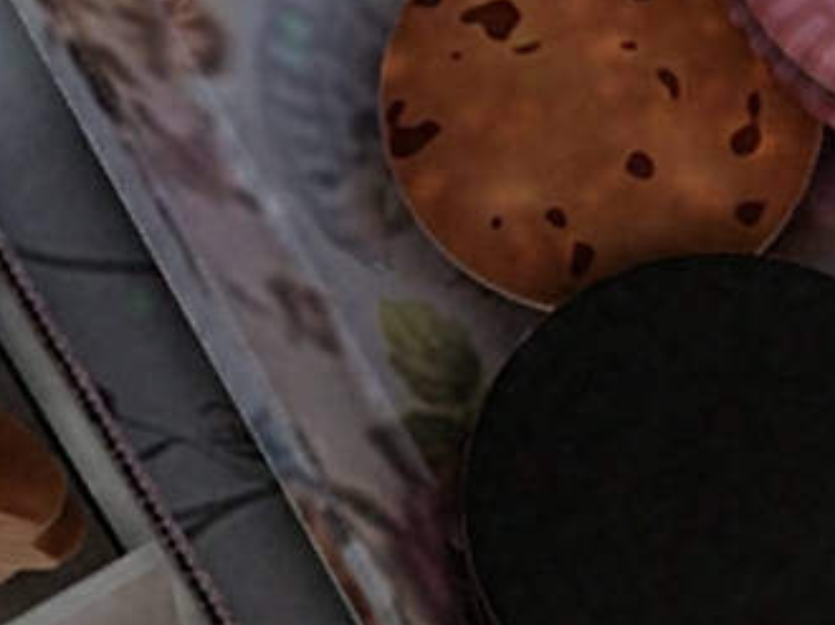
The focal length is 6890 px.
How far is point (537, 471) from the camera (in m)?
0.651
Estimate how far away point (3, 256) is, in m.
0.623
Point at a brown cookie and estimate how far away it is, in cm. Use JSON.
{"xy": [621, 140], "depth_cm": 66.1}
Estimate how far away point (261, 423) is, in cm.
66.0
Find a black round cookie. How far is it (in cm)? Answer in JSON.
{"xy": [674, 555], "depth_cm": 64.7}
